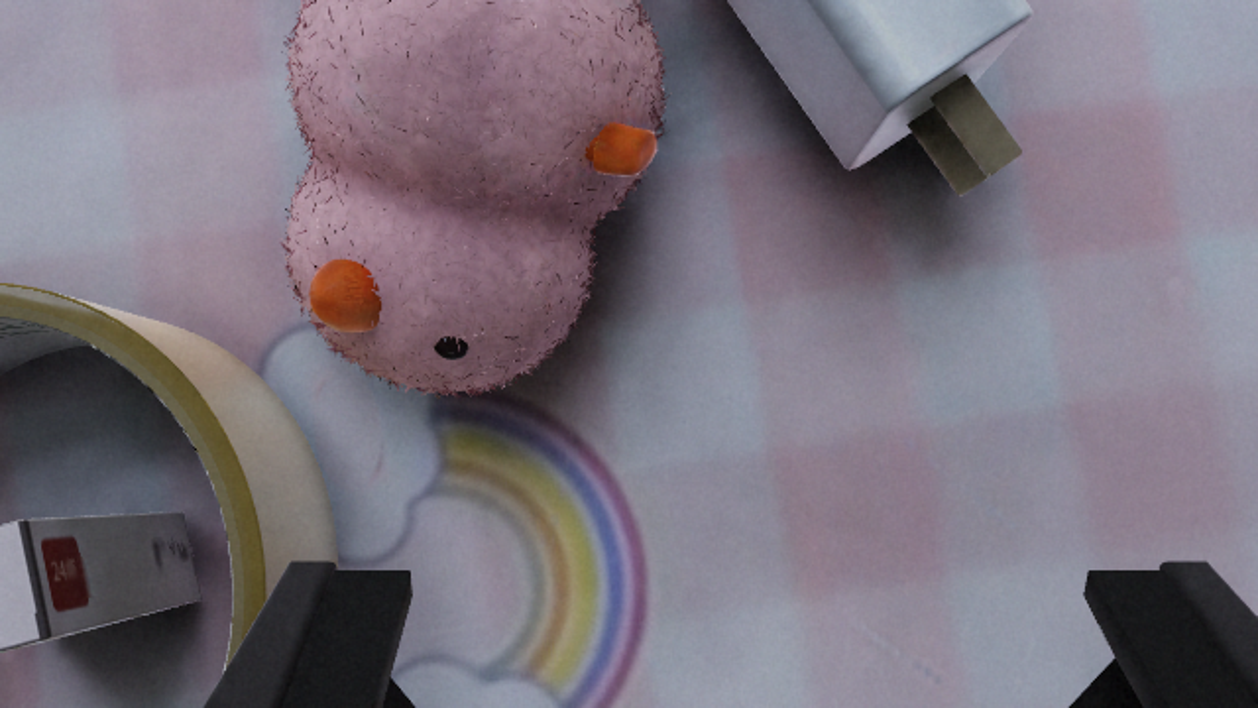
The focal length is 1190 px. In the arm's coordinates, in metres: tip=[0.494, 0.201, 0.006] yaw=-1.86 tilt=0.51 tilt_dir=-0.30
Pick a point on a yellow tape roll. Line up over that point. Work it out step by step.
Yellow tape roll: at (240, 421)
Where the gripper would land: (695, 548)
Gap right in the picture ≈ -0.069 m
Gap up in the picture ≈ 0.020 m
Picture right, in the arm's axes = (cos(yaw), sin(yaw)) = (cos(-1.86), sin(-1.86)) = (-0.285, -0.958)
Picture up, in the arm's axes = (-sin(yaw), cos(yaw)) = (0.958, -0.285)
Move = gap right × picture right + gap up × picture up = -0.069 × (-0.285, -0.958) + 0.020 × (0.958, -0.285) = (0.039, 0.060) m
Target = tip + move = (0.494, 0.201) + (0.039, 0.060) = (0.533, 0.261) m
Length of the move = √(0.039² + 0.060²) = 0.072 m
Lined up before moving (within 0.02 m)? 0.072 ≥ 0.02, so no
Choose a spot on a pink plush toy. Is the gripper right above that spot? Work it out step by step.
Pink plush toy: at (488, 140)
Where the gripper would land: (695, 548)
Gap right in the picture ≈ -0.031 m
Gap up in the picture ≈ 0.058 m
Picture right, in the arm's axes = (cos(yaw), sin(yaw)) = (cos(-1.86), sin(-1.86)) = (-0.285, -0.958)
Picture up, in the arm's axes = (-sin(yaw), cos(yaw)) = (0.958, -0.285)
Move = gap right × picture right + gap up × picture up = -0.031 × (-0.285, -0.958) + 0.058 × (0.958, -0.285) = (0.064, 0.013) m
Target = tip + move = (0.494, 0.201) + (0.064, 0.013) = (0.558, 0.214) m
Length of the move = √(0.064² + 0.013²) = 0.065 m
Lined up (within 0.02 m)? 0.065 ≥ 0.02, so no
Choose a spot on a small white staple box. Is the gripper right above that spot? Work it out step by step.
Small white staple box: at (36, 587)
Where the gripper would land: (695, 548)
Gap right in the picture ≈ -0.086 m
Gap up in the picture ≈ -0.001 m
Picture right, in the arm's axes = (cos(yaw), sin(yaw)) = (cos(-1.86), sin(-1.86)) = (-0.285, -0.958)
Picture up, in the arm's axes = (-sin(yaw), cos(yaw)) = (0.958, -0.285)
Move = gap right × picture right + gap up × picture up = -0.086 × (-0.285, -0.958) + (-0.001) × (0.958, -0.285) = (0.024, 0.083) m
Target = tip + move = (0.494, 0.201) + (0.024, 0.083) = (0.518, 0.284) m
Length of the move = √(0.024² + 0.083²) = 0.086 m
Lined up (within 0.02 m)? 0.086 ≥ 0.02, so no
